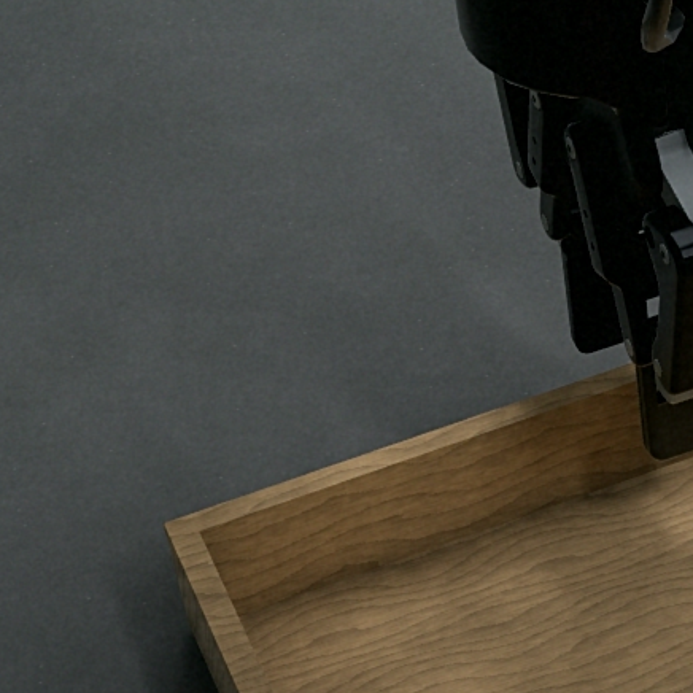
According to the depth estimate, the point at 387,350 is 87.7 centimeters from the camera.
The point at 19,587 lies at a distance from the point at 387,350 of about 13.9 centimeters.
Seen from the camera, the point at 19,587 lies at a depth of 82.0 centimeters.
